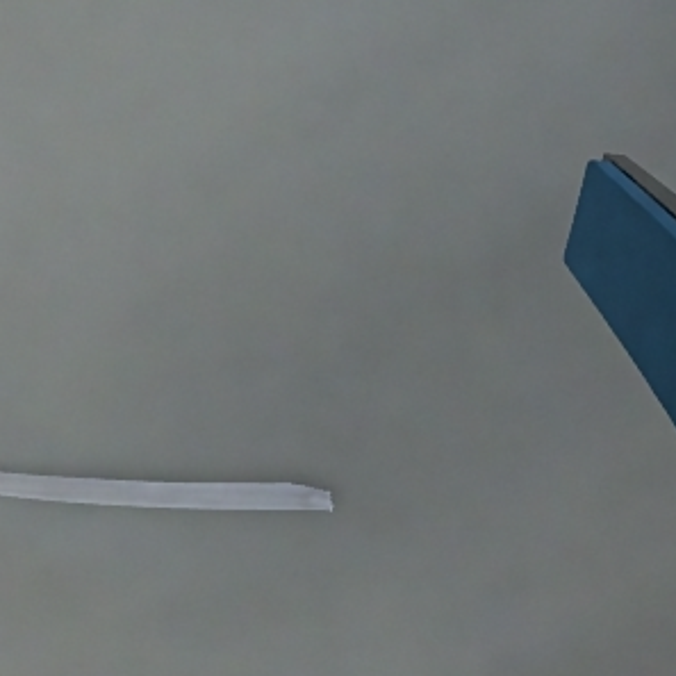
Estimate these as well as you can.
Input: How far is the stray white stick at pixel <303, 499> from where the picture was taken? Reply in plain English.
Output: The camera sees the stray white stick at pixel <303, 499> at a depth of 21.1 centimeters.
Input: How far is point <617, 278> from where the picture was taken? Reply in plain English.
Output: The camera sees point <617, 278> at a depth of 8.0 centimeters.
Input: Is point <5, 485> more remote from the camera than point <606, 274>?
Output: Yes
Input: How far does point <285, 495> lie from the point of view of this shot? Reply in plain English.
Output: Point <285, 495> is at a depth of 21.1 centimeters.
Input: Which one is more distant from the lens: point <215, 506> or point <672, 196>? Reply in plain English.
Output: Between point <215, 506> and point <672, 196>, the one lying at greater depth is point <215, 506>.
